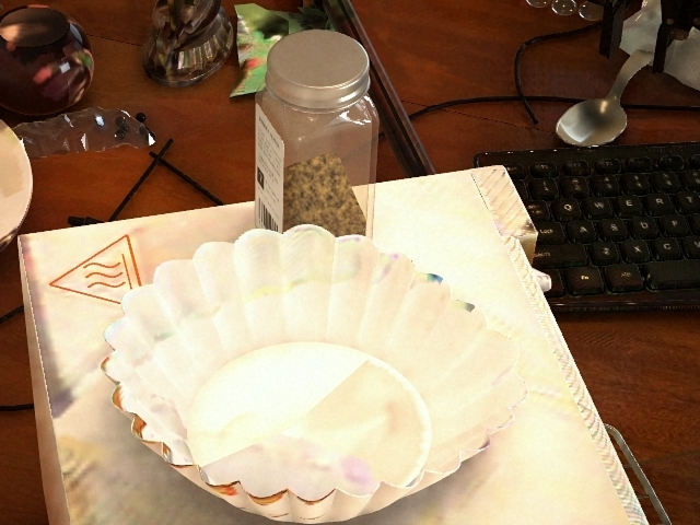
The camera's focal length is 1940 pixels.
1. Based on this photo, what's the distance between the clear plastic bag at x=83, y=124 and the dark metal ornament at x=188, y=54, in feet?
0.3ft.
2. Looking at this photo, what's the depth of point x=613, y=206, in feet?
3.9ft.
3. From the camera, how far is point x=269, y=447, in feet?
2.6ft.
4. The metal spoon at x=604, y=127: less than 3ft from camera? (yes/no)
No.
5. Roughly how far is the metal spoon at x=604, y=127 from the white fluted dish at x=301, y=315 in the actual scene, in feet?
1.6ft.
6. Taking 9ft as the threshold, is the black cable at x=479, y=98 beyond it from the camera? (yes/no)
No.
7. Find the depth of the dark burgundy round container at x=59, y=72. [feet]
4.0ft.
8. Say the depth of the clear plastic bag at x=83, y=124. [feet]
4.0ft.
